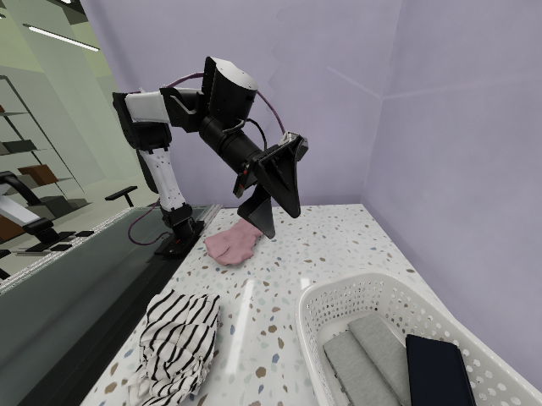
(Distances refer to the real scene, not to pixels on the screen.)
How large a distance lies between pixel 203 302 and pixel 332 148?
0.70 meters

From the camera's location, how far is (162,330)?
0.28 metres

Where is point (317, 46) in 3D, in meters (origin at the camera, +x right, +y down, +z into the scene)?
(0.156, -0.530, 0.554)

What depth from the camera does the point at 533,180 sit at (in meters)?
0.24

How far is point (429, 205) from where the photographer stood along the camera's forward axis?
0.41m

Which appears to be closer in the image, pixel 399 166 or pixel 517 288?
pixel 517 288

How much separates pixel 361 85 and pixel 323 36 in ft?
0.67

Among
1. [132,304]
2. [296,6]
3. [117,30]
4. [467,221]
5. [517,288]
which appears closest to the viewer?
[517,288]

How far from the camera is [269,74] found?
605 millimetres

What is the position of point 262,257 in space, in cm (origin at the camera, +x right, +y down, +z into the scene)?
(-2.9, 18.1, 54.2)

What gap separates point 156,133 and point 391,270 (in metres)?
0.74

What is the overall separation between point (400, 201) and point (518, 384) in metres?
0.41

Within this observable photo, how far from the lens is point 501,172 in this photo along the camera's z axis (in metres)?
0.27

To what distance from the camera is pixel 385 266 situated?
1.540ft

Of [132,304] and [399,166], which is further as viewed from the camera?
[399,166]

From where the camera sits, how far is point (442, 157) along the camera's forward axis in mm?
375

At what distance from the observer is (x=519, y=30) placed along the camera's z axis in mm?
245
